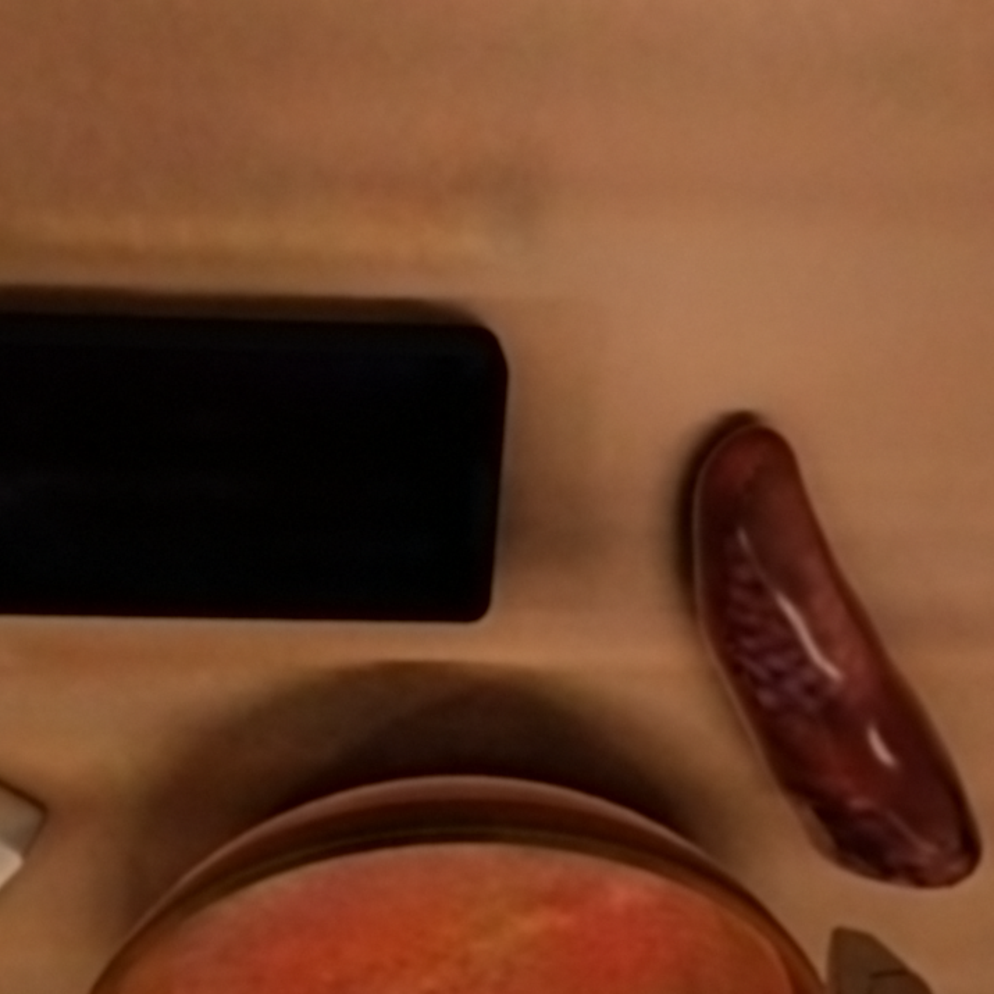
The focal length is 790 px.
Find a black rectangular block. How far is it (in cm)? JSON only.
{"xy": [242, 438], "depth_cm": 16.1}
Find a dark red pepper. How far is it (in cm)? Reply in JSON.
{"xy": [762, 538], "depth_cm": 17.5}
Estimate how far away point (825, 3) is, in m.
0.15
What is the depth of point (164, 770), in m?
0.23
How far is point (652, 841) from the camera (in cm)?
18.6
